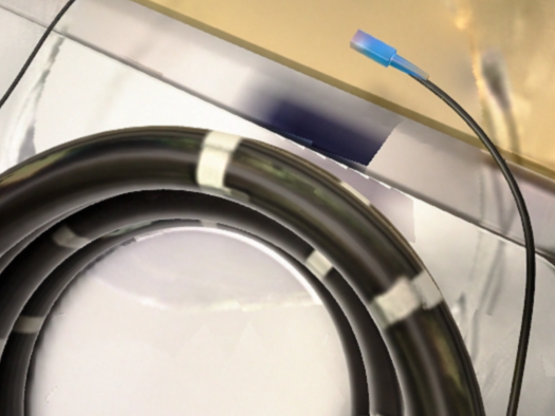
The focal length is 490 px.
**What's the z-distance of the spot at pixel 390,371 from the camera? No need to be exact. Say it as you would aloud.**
Eleven inches.

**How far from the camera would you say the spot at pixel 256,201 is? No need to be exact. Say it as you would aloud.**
Nine inches.

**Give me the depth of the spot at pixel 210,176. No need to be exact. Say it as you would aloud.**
Nine inches.

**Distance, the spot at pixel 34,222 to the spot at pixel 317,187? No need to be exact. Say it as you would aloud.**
Six inches.

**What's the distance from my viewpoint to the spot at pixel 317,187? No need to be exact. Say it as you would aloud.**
Nine inches.

